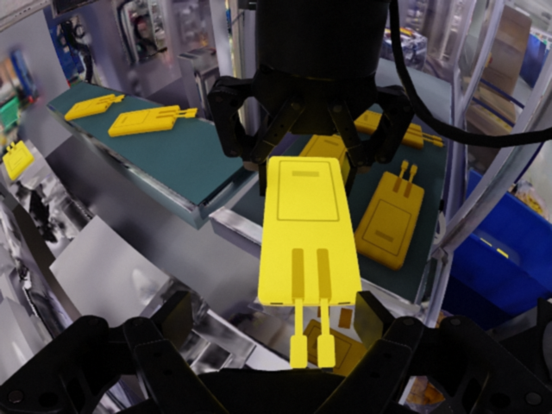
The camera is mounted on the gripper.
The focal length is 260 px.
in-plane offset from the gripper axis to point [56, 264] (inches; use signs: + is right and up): [-11.4, -1.2]
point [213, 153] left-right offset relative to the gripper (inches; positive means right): -3.8
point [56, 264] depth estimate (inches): 9.9
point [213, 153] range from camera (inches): 15.5
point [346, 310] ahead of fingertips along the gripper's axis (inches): 11.5
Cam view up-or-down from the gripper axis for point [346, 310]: down
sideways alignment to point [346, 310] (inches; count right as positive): +5.1
